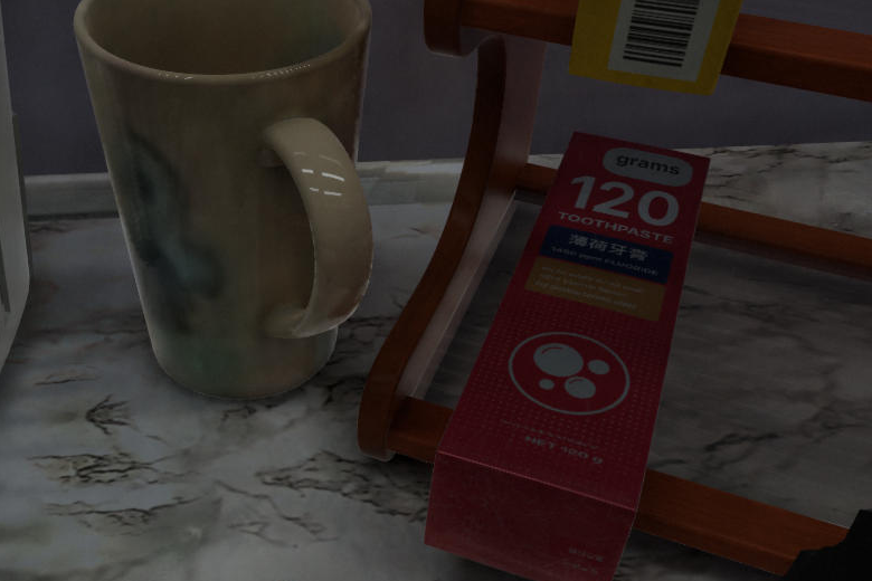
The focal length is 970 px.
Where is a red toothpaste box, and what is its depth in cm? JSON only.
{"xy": [547, 483], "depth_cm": 26.2}
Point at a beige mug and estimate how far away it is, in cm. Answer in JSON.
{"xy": [271, 202], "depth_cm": 30.9}
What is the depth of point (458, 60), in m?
0.47
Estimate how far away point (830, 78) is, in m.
0.24
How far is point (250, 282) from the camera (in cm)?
33.1
